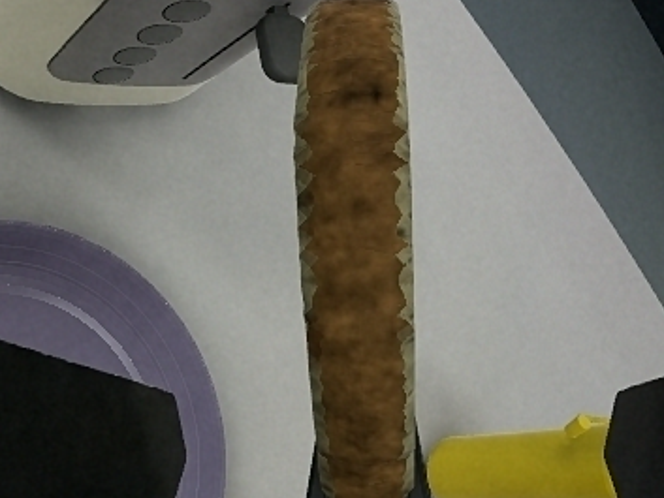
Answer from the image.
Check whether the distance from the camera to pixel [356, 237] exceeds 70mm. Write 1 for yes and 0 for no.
1
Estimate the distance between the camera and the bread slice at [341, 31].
Maybe 143mm.
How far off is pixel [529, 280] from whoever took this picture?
The camera is 592mm from pixel [529, 280].
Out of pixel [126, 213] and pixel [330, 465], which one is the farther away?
I think pixel [126, 213].
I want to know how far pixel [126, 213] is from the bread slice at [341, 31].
About 249mm.
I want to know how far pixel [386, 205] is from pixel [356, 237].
Around 8mm, point to point.
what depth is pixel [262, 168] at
433mm.
